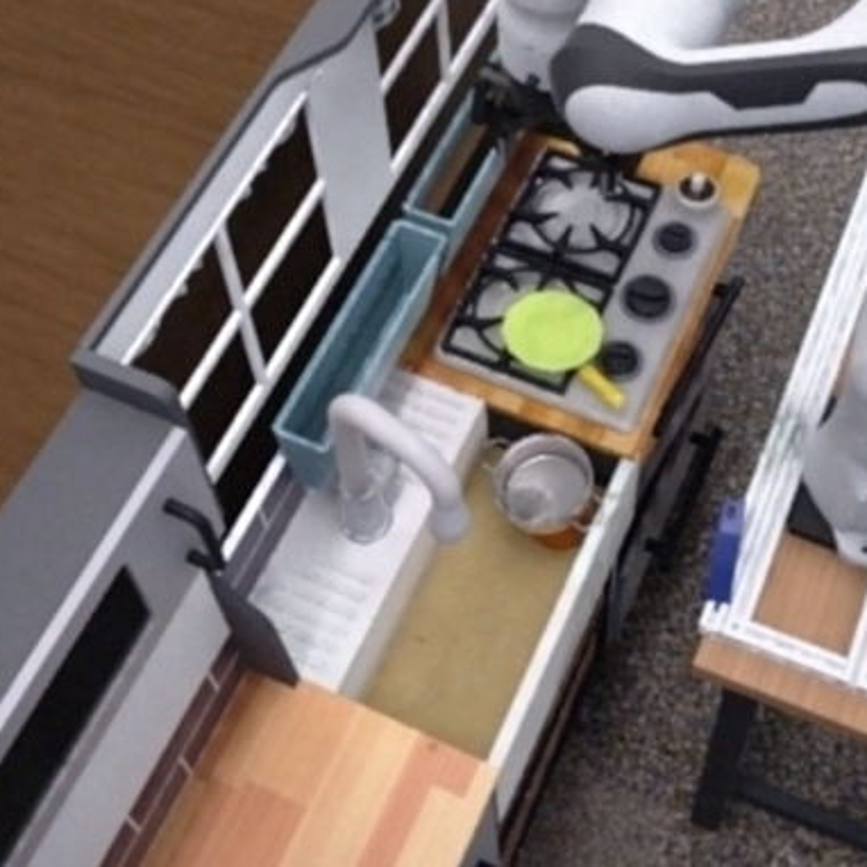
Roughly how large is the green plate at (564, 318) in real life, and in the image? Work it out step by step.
Physical size ≈ 9.6 cm
Opposite edges: (506, 317), (599, 344)
Size in the image = √((599 - 506)² + (344 - 317)²) = 97 px
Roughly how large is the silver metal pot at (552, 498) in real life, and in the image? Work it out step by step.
Physical size ≈ 9.9 cm
Opposite edges: (492, 488), (592, 481)
Size in the image = √((592 - 492)² + (488 - 481)²) = 100 px
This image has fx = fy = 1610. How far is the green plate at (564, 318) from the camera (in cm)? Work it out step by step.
Depth = focal length · physical size / size in the image = 1610 · 9.6 / 97 = 159.3 cm
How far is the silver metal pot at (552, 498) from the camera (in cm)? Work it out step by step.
Depth = focal length · physical size / size in the image = 1610 · 9.9 / 100 = 159.4 cm
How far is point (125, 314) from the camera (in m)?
1.062
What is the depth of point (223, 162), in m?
1.124
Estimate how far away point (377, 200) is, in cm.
145.4
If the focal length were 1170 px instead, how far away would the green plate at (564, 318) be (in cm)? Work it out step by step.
Depth = focal length · physical size / size in the image = 1170 · 9.6 / 97 = 115.8 cm
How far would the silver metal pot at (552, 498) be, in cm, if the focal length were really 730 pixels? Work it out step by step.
Depth = focal length · physical size / size in the image = 730 · 9.9 / 100 = 72.3 cm
